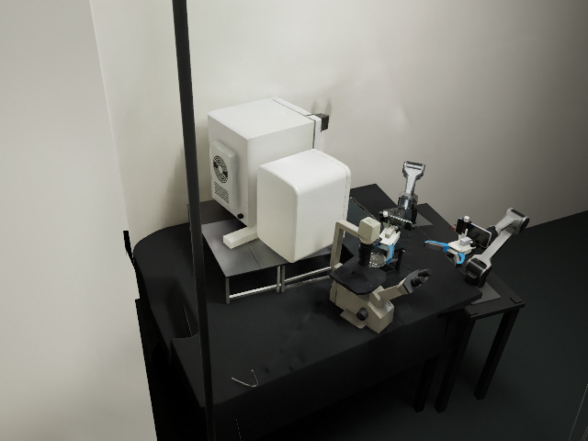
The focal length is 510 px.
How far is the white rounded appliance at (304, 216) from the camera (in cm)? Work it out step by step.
Actual size ~ 45.0 cm
Endpoints: (304, 151), (304, 258)
Apparent size = 258 - 151 = 107 px
Depth = focal length * actual size / apparent size = 510 * 45.0 / 107 = 214.5 cm
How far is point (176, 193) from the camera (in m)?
2.516
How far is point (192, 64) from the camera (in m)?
2.213
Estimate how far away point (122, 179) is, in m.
2.206
